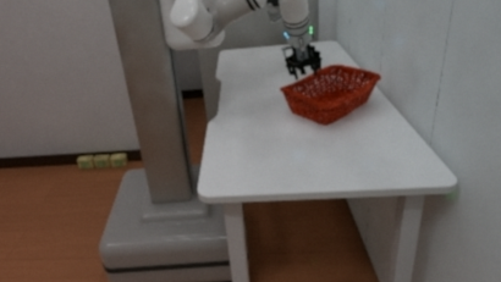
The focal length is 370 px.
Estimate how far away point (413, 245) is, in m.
0.944
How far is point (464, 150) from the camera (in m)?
0.779
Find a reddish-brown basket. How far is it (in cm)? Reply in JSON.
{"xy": [313, 110], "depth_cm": 106.6}
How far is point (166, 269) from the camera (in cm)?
135.5
